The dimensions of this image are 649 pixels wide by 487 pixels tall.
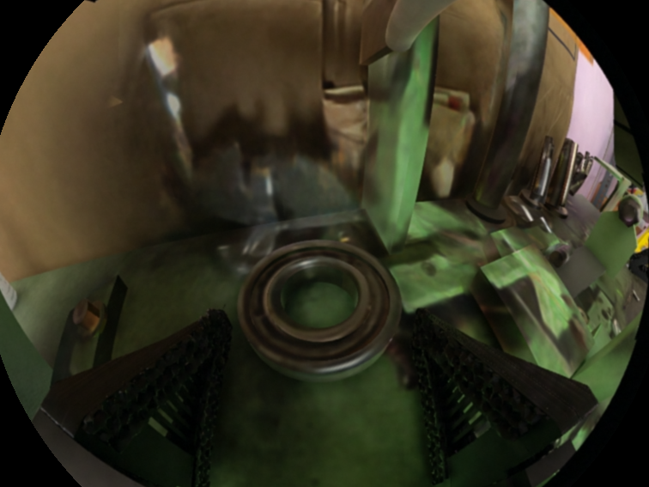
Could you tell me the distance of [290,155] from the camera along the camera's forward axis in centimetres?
16.2

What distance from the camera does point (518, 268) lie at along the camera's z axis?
10.9cm

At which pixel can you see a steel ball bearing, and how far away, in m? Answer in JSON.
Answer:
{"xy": [379, 301], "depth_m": 0.112}

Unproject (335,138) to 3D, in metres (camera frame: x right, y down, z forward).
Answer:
(0.008, -0.077, 0.162)

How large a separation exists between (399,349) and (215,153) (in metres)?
0.17

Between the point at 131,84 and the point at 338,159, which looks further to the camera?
the point at 338,159

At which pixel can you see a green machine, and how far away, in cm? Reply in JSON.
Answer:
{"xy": [389, 203], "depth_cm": 14.3}

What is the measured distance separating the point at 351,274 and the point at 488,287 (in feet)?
0.25

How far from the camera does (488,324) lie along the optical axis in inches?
4.34

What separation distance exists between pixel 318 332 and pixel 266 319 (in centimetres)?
2.6

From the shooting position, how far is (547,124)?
0.632 feet

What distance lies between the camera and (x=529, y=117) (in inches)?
4.80

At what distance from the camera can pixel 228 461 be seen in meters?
0.06

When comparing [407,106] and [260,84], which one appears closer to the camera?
[407,106]

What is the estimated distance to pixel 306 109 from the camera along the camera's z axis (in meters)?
0.14

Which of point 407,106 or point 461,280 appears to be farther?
point 461,280

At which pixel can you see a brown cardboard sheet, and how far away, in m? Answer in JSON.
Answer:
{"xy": [567, 128], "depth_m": 0.198}

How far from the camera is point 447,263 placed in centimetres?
14.7

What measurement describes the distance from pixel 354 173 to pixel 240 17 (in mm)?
142

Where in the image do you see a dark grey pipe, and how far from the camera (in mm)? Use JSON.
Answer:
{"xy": [528, 74], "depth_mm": 98}

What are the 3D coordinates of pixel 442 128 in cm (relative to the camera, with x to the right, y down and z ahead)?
(9.9, -9.7, 16.6)
